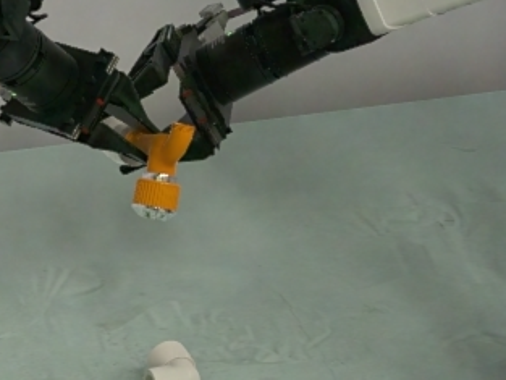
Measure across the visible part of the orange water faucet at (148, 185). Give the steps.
Real size ~ 7.1 cm
Edge pixels: (142, 216), (159, 134)
Size in the image = sqrt((159 - 142)**2 + (216 - 134)**2) = 84 px
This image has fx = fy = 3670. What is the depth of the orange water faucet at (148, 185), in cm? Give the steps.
Depth = focal length * real size / size in the image = 3670 * 7.1 / 84 = 310.2 cm
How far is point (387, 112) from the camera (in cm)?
378.6
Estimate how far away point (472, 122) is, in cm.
374.9
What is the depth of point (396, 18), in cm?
308.1
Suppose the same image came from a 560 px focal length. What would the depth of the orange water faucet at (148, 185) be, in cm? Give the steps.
Depth = focal length * real size / size in the image = 560 * 7.1 / 84 = 47.3 cm
